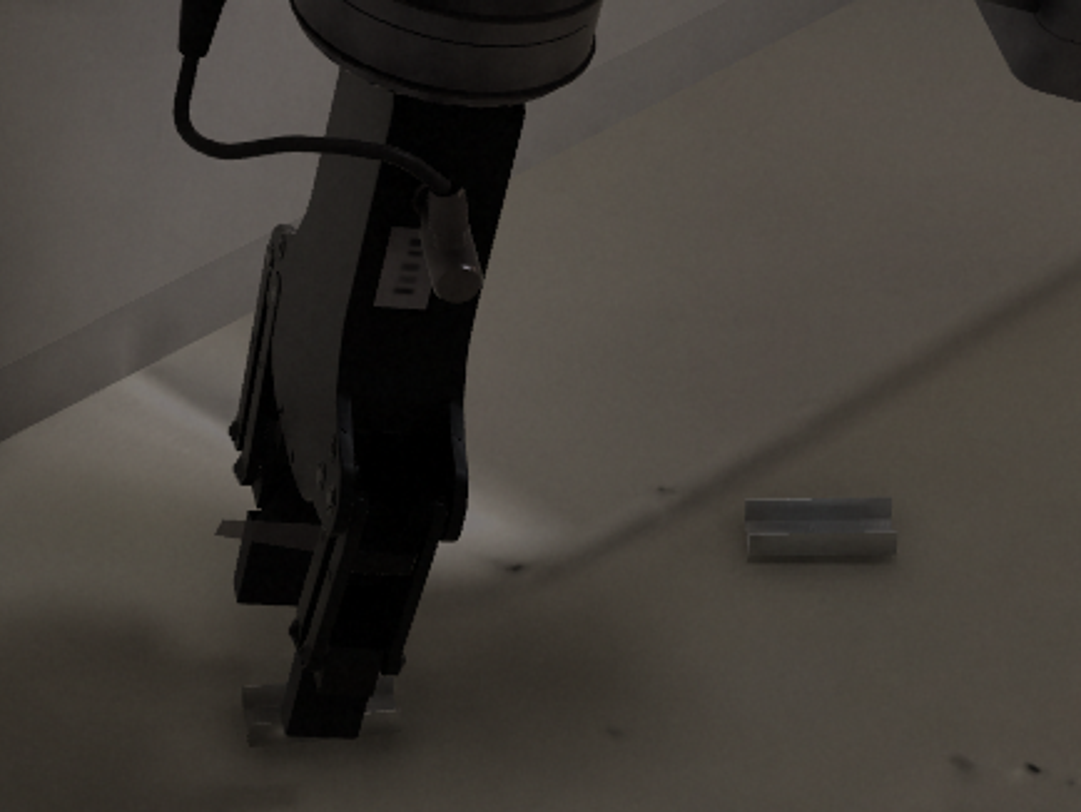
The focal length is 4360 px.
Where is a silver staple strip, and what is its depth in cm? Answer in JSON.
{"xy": [823, 526], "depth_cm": 95.2}
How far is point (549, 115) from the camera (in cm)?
106.3
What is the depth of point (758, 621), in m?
0.93
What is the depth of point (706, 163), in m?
1.07
